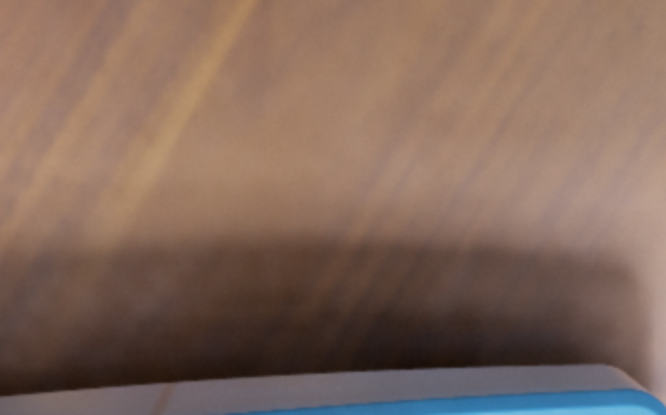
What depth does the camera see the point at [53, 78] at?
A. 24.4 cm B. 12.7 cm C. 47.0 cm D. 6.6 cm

A

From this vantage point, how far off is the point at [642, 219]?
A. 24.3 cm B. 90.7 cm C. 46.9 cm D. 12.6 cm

A

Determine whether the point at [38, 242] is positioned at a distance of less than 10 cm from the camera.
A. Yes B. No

B

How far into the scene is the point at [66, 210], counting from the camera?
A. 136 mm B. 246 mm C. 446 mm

B

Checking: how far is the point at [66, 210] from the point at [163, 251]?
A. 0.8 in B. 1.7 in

A

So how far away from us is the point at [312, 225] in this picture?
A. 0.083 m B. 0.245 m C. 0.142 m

B

